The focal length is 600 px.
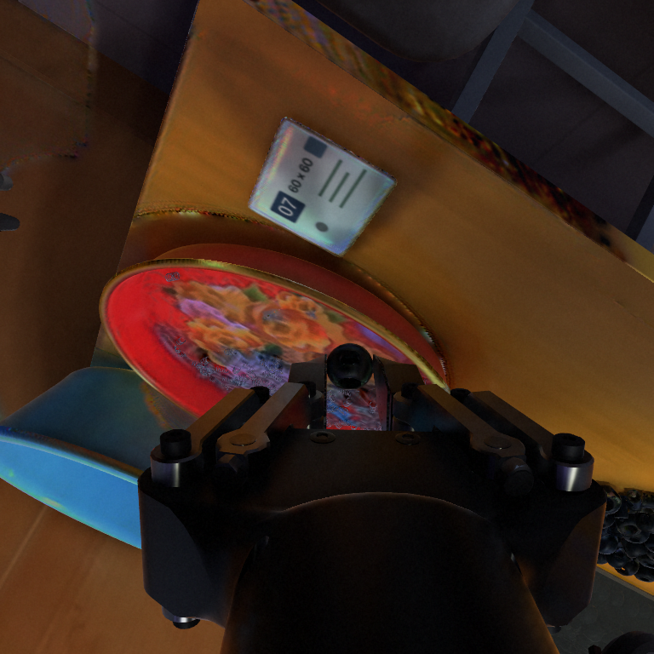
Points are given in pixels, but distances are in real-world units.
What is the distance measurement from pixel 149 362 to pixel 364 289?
18.7 cm

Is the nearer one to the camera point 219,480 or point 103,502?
point 219,480

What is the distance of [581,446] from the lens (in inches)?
4.55

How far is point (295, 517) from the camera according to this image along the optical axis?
3.65 inches

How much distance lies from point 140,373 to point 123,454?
0.185 ft

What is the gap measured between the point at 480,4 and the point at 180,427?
36.2 centimetres

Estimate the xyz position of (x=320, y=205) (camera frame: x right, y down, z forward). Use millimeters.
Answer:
(-3, -52, 259)

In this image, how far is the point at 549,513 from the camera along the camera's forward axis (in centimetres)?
11.1

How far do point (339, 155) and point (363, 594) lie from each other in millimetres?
189

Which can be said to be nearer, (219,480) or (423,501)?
(423,501)

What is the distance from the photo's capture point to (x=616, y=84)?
59.3 cm

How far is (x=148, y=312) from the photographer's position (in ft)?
1.278

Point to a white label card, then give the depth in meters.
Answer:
(317, 173), 0.244 meters

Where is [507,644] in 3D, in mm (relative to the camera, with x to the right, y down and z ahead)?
(20, 35, 67)

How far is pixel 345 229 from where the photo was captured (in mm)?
266

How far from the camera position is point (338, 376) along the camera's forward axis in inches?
8.81

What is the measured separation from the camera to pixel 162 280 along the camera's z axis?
353 millimetres

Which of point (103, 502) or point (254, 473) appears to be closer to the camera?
point (254, 473)
